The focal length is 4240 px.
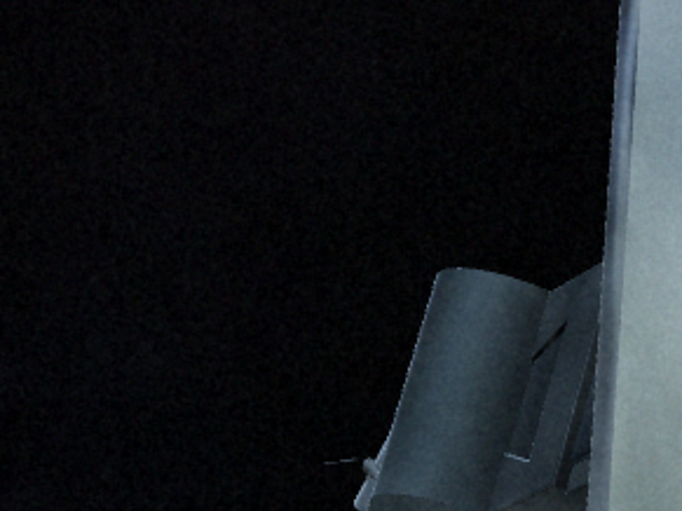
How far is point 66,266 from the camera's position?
71.2cm

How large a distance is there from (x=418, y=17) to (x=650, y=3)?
1.330 feet

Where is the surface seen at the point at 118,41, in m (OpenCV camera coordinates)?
(-0.036, -0.035, 0.696)

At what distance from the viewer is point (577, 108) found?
2.319ft

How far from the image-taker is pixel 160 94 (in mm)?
700

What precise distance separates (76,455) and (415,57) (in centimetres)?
9.2

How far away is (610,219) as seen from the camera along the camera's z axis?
0.291m

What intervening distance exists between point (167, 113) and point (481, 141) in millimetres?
53

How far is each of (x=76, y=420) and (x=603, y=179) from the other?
99 millimetres

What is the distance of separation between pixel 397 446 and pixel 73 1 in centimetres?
37.0

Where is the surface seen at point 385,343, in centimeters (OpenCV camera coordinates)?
(0.8, 1.5, 72.3)

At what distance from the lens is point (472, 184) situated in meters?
0.711

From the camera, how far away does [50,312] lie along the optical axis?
0.716 m

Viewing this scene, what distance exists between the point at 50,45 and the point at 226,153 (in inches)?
1.38

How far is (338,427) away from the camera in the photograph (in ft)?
2.391

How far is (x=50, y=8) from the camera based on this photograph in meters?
0.692

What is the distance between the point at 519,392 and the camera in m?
0.329

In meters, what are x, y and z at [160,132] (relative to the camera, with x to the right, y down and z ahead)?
(-0.030, -0.020, 0.703)
